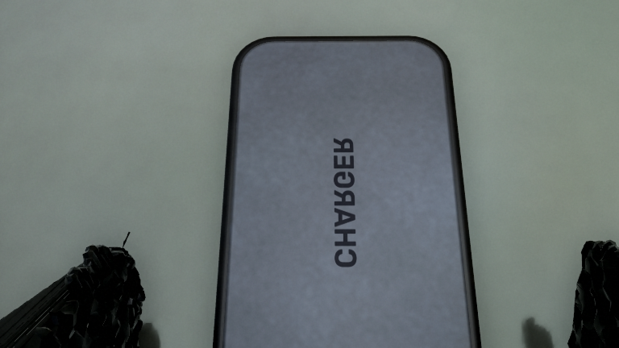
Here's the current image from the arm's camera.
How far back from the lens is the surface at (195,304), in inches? 4.9 in.
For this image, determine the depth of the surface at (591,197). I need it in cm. I'd estimate 13.2 cm.
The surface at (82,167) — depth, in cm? That's 13.8 cm.
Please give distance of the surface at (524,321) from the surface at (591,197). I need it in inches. That's roughly 1.3 in.
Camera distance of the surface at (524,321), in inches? Roughly 4.8 in from the viewpoint.
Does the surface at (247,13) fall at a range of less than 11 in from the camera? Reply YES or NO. YES.
